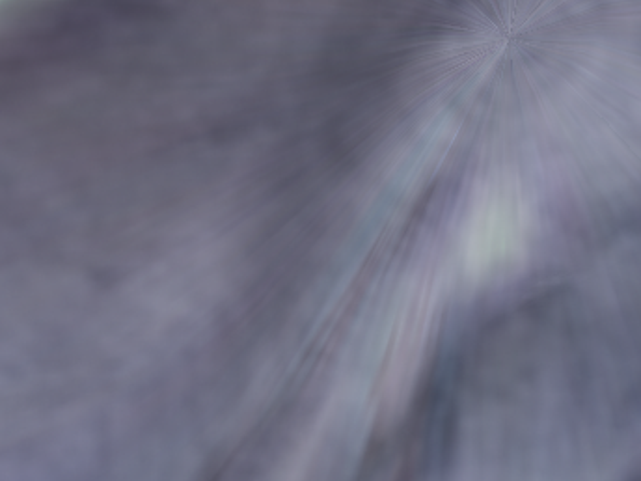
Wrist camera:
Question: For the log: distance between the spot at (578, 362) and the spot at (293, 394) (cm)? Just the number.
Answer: 2.7

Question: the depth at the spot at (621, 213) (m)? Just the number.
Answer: 0.111

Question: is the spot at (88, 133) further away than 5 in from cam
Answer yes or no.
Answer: no

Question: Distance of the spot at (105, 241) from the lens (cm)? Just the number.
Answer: 8.4

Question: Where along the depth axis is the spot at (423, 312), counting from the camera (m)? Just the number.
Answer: 0.110

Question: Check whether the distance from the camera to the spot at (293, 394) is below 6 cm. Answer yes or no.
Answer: no

